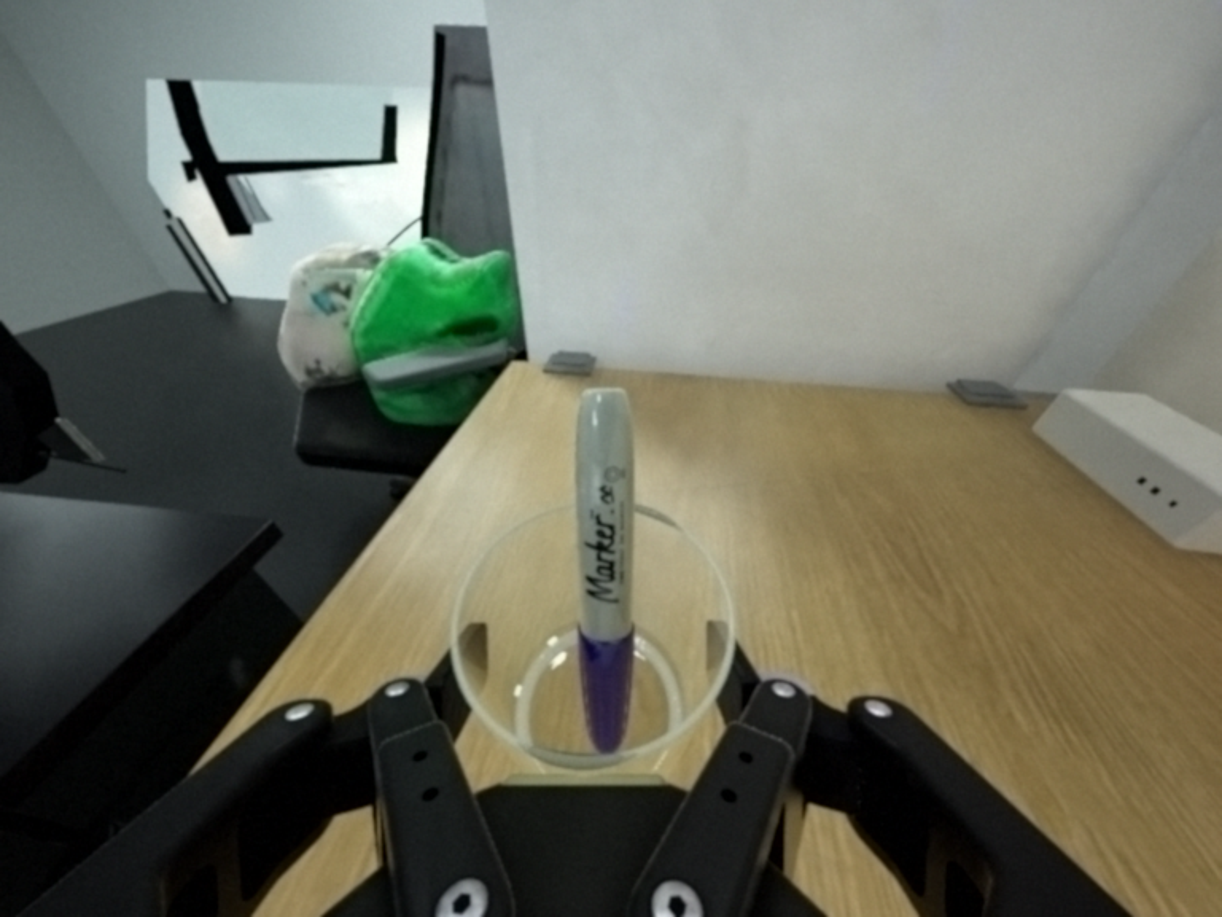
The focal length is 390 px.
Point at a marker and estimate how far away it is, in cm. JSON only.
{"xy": [602, 432], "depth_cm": 12.3}
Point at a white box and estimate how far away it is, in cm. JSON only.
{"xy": [1155, 479], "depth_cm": 33.8}
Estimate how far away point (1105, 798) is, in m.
0.20
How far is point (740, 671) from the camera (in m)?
0.10
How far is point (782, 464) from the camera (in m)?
0.40
